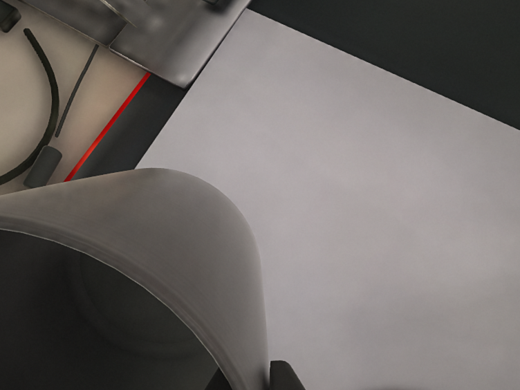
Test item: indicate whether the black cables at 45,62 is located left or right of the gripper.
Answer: left
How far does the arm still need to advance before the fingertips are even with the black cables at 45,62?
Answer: approximately 0.237 m
